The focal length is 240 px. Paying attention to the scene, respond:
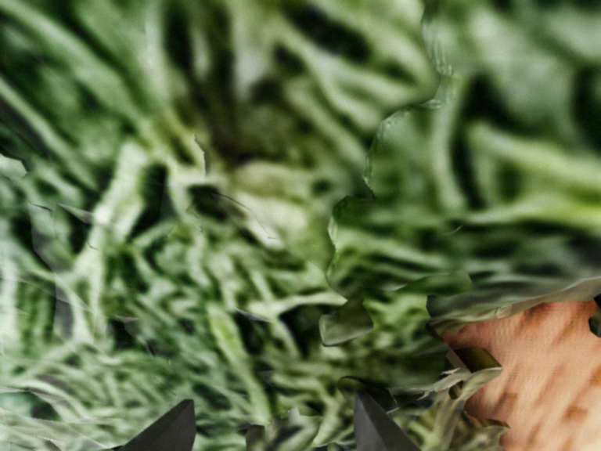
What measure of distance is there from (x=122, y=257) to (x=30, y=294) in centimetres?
3.3

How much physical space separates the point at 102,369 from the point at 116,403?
0.055ft

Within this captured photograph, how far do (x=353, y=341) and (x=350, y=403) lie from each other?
0.075ft

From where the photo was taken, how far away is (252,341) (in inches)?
3.03

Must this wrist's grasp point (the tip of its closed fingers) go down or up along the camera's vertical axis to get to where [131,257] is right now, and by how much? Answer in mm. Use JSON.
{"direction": "up", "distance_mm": 51}

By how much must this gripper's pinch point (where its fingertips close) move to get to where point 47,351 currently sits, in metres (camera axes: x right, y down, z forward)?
(-0.075, -0.019, 0.001)

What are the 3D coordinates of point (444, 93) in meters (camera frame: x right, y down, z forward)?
(0.025, -0.023, 0.041)

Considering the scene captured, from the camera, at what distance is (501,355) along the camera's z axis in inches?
3.36

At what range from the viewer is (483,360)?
3.09 inches

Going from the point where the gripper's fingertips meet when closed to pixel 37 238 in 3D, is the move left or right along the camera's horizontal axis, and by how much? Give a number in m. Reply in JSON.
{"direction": "left", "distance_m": 0.065}

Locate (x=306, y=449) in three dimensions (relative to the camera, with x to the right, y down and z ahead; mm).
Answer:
(2, 80, 85)

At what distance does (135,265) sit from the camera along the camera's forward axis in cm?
7.1

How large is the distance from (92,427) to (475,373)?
5.52 inches

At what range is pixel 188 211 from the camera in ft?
0.208

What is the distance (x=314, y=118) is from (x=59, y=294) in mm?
92

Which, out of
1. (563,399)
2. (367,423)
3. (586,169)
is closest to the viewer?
(586,169)

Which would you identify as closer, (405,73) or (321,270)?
(405,73)

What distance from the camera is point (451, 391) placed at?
87 millimetres

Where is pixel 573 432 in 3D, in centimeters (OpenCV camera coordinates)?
(10.4, 7.9, 9.1)

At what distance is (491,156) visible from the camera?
41 mm

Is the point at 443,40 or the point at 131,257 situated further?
the point at 131,257

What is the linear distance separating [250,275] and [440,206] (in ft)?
0.169

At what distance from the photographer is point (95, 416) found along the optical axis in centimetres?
8.8

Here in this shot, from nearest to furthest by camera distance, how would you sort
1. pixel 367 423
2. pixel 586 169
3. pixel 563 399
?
pixel 586 169
pixel 367 423
pixel 563 399

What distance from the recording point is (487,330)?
82 mm

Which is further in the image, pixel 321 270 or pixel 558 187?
pixel 321 270

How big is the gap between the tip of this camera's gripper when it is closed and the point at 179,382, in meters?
0.036
